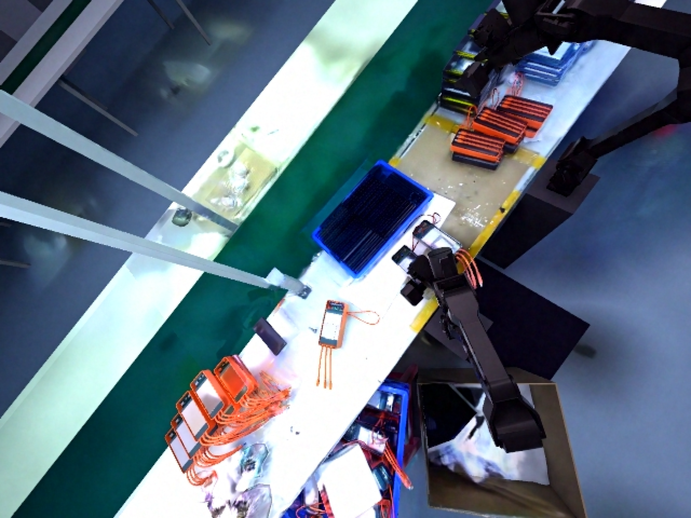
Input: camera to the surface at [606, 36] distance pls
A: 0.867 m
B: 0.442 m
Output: B: 0.442 m
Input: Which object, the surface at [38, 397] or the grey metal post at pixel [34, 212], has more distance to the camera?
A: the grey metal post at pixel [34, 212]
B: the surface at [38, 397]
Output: B: the surface at [38, 397]
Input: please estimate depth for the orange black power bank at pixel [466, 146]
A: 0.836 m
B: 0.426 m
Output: A: 0.836 m
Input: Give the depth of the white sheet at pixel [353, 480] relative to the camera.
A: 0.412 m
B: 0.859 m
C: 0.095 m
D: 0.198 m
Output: B: 0.859 m
